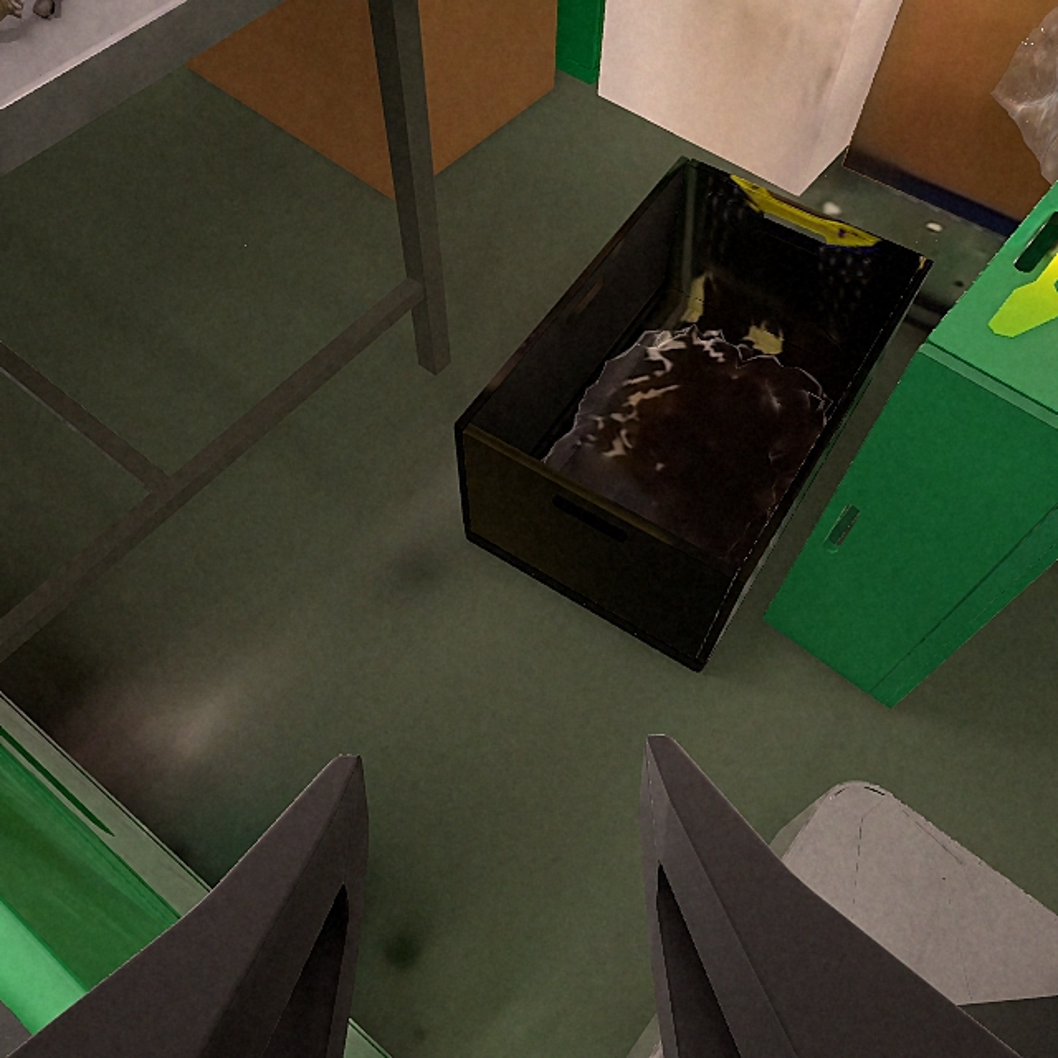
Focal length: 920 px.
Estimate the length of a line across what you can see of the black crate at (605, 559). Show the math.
Physical span ≈ 66.0 cm
Opposite edges: (554, 590), (782, 196)
Span in the image = sqrt((782 - 554)^2 + (590 - 196)^2) = 455 px
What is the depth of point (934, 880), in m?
0.891
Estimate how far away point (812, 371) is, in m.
1.509
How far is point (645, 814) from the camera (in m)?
0.109
